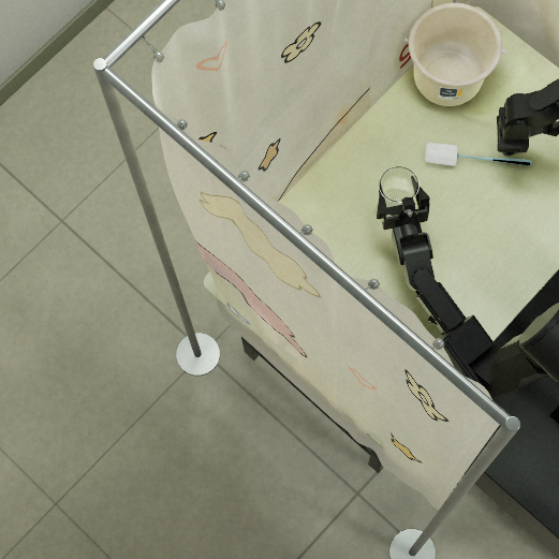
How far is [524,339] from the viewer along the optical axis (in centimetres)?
251.9

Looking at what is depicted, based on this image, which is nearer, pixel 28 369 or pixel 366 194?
pixel 366 194

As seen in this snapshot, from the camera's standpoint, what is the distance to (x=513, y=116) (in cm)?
280.1

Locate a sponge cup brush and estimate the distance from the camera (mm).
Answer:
(431, 152), 3065 mm

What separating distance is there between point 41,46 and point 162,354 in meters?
1.041

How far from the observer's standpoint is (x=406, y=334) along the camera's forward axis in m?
1.846

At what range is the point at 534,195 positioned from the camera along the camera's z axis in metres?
3.078

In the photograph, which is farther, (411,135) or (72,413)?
(72,413)

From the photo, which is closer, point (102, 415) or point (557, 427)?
point (557, 427)

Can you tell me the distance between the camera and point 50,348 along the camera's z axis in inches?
147.94

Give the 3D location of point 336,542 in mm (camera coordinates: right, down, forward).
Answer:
(157, 727, 3574)

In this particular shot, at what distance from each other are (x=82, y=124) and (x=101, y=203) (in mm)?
269

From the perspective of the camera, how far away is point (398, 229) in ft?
9.360

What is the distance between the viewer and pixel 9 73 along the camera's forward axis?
12.865ft

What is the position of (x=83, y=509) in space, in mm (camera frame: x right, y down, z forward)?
(-551, 645, 3616)

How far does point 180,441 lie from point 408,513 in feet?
2.200

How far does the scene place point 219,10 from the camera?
6.795 feet

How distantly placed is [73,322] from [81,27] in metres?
0.960
